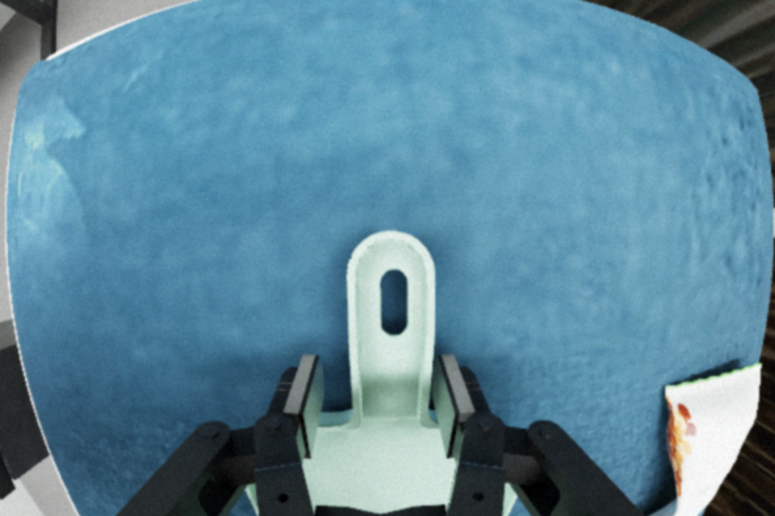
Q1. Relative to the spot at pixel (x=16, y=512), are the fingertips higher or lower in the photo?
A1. higher

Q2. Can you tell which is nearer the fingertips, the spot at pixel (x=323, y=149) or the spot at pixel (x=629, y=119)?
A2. the spot at pixel (x=323, y=149)

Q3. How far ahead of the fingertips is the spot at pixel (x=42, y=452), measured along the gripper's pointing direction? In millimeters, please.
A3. 42 mm

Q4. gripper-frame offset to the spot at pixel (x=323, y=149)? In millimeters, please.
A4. 25 mm to the left / 87 mm up / 51 mm forward

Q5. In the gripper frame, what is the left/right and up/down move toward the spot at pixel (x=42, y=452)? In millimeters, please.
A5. 385 mm to the left / 189 mm down

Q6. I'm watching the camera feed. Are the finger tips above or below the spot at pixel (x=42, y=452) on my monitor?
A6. above

